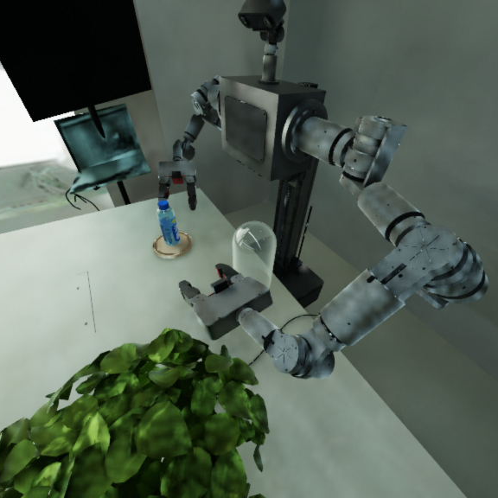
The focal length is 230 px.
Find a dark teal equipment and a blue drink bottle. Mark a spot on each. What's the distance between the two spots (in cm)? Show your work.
Dark teal equipment: at (122, 156), depth ~ 139.0 cm
Blue drink bottle: at (169, 222), depth ~ 93.0 cm
Gap in the image plane ~ 64.5 cm
Depth gap = 139.0 - 93.0 = 46.0 cm
Straight-line distance = sqrt(gap in the image plane**2 + depth gap**2) = sqrt(64.5**2 + 46.0**2) = 79.2 cm
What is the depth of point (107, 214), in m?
1.190
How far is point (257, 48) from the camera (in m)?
1.715
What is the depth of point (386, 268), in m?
0.355
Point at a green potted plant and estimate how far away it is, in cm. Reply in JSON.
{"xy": [161, 422], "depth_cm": 31.7}
